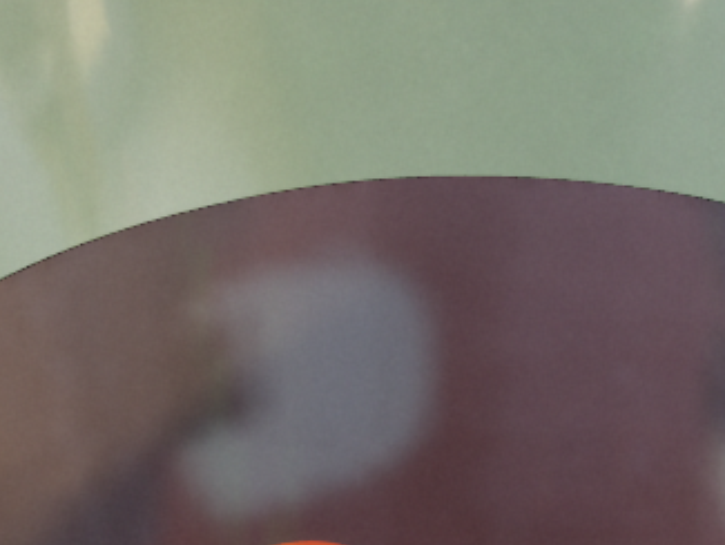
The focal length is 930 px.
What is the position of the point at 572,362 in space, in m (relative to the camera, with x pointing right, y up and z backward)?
(0.021, -0.009, -0.091)

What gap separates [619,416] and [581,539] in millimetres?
17

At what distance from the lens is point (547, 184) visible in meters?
0.084

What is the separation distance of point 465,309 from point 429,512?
1.02 inches

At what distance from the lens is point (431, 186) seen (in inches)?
3.38

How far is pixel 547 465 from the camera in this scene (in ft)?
0.318

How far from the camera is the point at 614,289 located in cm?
8.6

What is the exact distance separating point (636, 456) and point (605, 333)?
1.4cm

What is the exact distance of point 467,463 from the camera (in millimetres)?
99

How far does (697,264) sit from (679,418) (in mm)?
16

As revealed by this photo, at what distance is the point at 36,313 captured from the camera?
7.3 centimetres

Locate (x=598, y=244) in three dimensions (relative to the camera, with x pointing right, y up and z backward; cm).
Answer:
(2.2, 0.3, -8.5)

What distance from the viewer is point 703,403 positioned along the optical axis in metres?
0.085

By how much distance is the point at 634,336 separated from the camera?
0.284 feet

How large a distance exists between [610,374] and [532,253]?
0.048 feet

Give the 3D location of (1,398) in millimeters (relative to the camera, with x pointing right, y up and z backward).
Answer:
(-27, -9, -71)

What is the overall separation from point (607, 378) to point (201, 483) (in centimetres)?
4.1

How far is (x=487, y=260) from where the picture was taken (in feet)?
0.290
